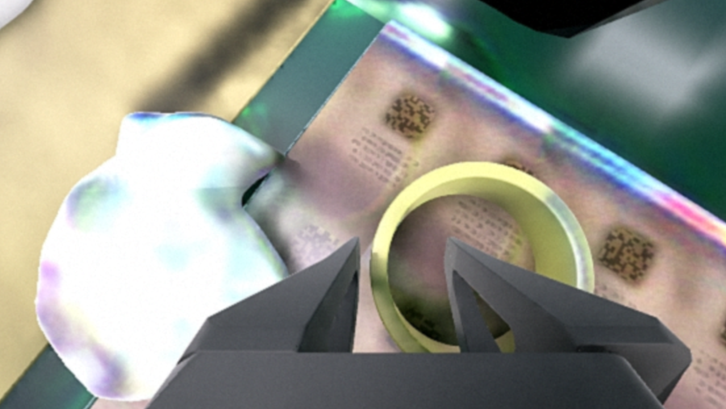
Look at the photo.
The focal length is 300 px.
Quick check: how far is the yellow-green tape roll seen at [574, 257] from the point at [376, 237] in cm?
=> 8.0 centimeters
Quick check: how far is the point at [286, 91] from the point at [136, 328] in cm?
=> 13.1 centimeters
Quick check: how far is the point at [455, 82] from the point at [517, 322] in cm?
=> 14.2 centimeters
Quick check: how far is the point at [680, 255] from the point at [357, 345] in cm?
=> 17.1 centimeters
